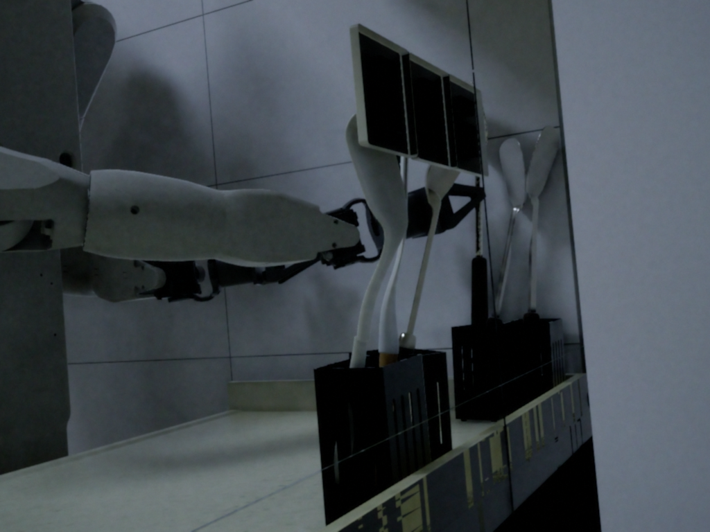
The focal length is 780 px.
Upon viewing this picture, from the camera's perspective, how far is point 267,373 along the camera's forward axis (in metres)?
1.318

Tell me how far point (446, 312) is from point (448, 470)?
558 millimetres

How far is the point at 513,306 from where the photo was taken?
1.115 meters

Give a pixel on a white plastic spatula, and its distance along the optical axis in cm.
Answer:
(385, 200), 56.8 cm

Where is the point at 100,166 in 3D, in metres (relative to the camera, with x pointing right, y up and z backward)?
(-0.489, 0.191, -1.499)

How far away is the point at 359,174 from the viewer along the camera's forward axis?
0.554 metres

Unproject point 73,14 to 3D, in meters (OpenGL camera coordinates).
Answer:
(-0.459, 0.410, -1.270)

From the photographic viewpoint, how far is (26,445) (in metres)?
1.092

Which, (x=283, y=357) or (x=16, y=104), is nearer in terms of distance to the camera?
(x=16, y=104)

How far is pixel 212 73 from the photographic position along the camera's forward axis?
1.367m

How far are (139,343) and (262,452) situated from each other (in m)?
0.581

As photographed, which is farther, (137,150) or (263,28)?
(137,150)

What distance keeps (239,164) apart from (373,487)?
0.851 m

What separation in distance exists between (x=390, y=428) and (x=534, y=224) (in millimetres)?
522

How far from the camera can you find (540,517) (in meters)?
0.838

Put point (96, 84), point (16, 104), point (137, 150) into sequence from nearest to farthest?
point (16, 104)
point (96, 84)
point (137, 150)

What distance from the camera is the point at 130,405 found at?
146.9 cm

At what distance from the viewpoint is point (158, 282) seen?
1.136 metres
